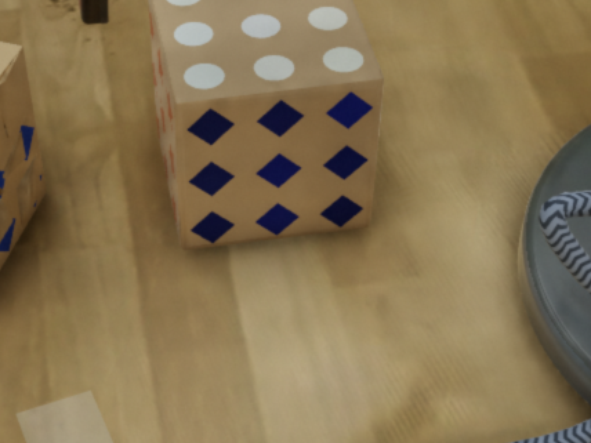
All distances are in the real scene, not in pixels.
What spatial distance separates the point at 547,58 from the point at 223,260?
0.140m

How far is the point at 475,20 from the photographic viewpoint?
469 millimetres

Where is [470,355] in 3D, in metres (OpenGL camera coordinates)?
(0.046, -0.036, -0.363)

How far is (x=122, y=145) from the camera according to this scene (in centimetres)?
42.0

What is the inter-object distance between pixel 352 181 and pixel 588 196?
0.084 meters

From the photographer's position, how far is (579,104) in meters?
0.438

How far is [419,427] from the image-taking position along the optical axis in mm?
346

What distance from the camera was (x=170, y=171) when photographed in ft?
1.272

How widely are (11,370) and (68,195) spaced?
6.8 centimetres

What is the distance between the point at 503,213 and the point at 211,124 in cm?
9.8

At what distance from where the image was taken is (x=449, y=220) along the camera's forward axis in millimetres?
400

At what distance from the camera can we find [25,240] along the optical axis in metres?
0.389

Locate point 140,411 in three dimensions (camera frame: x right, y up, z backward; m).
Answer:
(-0.040, -0.049, -0.346)

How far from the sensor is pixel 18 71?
36.2 centimetres

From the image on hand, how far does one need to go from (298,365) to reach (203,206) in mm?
52

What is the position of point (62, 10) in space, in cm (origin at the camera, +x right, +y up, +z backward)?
(-8.1, 7.4, -47.0)

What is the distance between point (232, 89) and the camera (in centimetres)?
35.2

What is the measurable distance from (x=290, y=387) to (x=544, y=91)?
0.147 m
